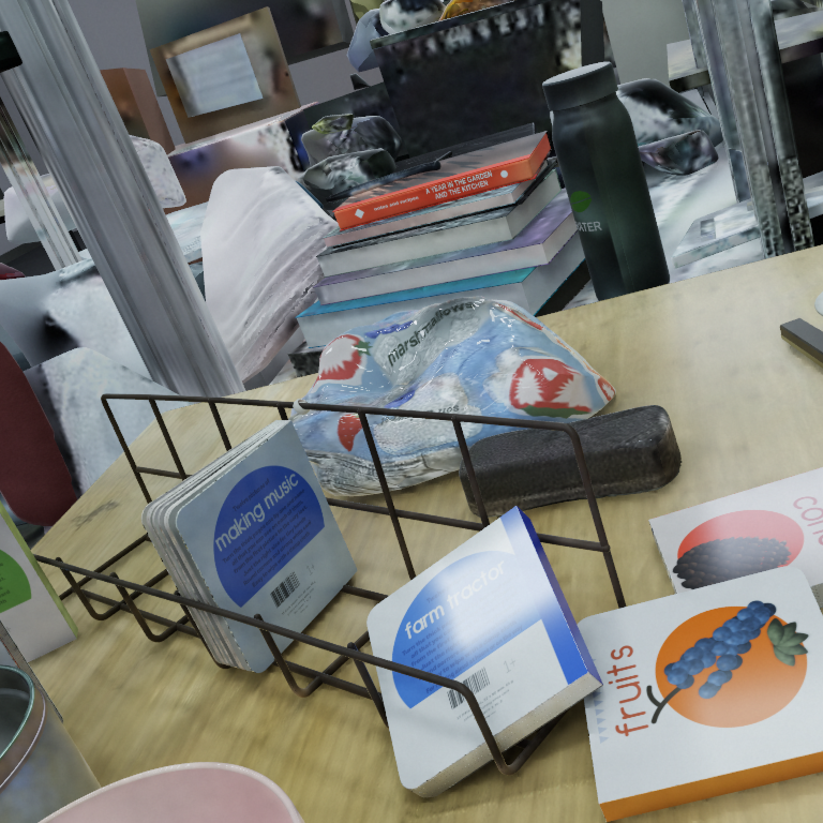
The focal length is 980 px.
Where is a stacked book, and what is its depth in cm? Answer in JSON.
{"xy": [489, 260], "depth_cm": 97.7}
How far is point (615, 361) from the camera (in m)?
0.733
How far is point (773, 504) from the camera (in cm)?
48.0
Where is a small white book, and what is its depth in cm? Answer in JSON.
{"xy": [714, 692], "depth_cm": 37.1}
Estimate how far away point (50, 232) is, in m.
1.244
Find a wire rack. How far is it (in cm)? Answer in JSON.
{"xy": [499, 761], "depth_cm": 37.8}
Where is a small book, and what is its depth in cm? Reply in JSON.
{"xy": [256, 506], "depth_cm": 49.6}
